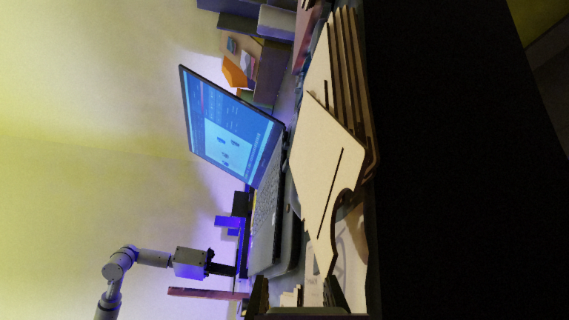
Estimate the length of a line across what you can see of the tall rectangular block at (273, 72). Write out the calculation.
True size ≈ 7.6 cm
Opposite edges: (258, 70), (284, 74)
Size in pixels = √((284 - 258)² + (74 - 70)²) = 26 px
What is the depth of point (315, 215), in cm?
21.9
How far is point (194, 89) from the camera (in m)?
0.589
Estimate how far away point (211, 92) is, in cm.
57.2
